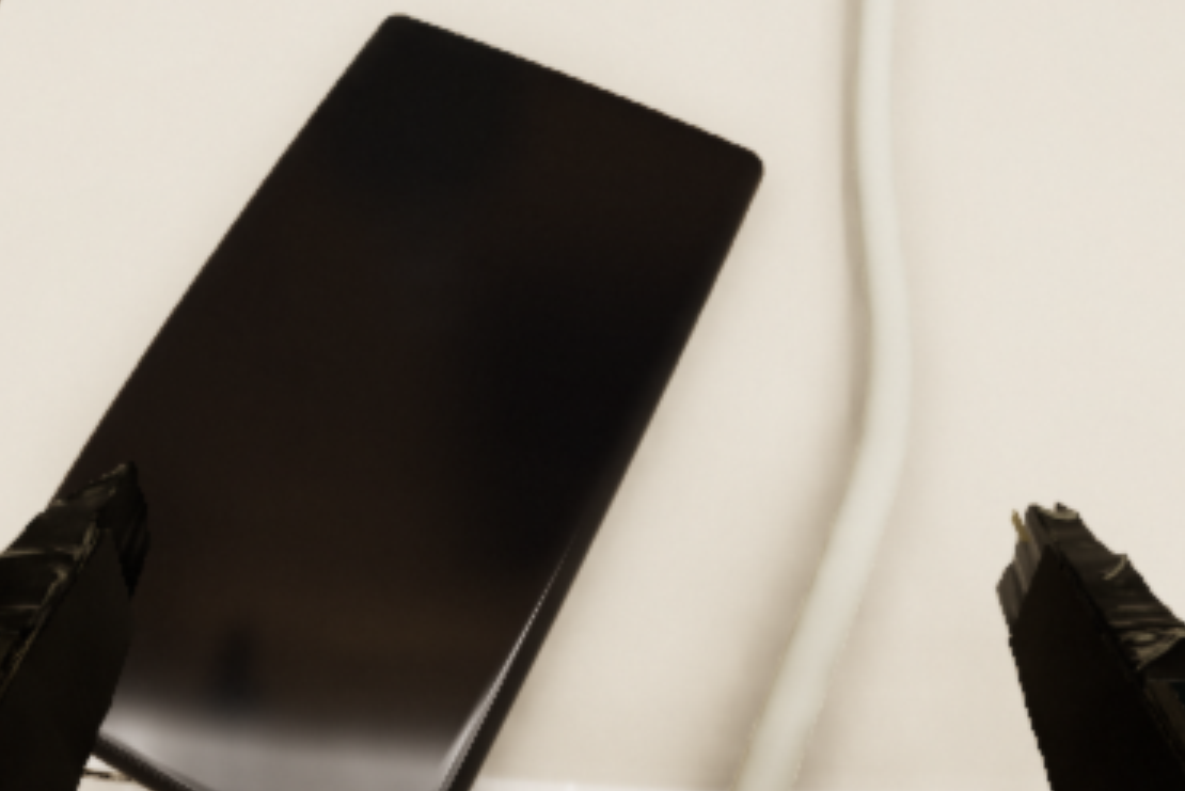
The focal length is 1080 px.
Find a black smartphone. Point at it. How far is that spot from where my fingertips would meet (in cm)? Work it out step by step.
Where the fingertips would meet: at (578, 515), depth ~ 12.3 cm
Black smartphone: at (395, 264), depth ~ 16.8 cm
Ahead = object depth - fingertip depth = 16.8 - 12.3 = 4.5 cm
Right of the fingertips ~ -2.5 cm
Down from the fingertips ~ -3.7 cm
Distance = sqrt(ahead**2 + right**2 + down**2) = sqrt(4.5**2 + (-2.5)**2 + (-3.7)**2) = 6.3 cm
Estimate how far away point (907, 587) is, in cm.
15.9
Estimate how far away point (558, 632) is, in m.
0.156
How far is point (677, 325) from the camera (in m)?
0.166
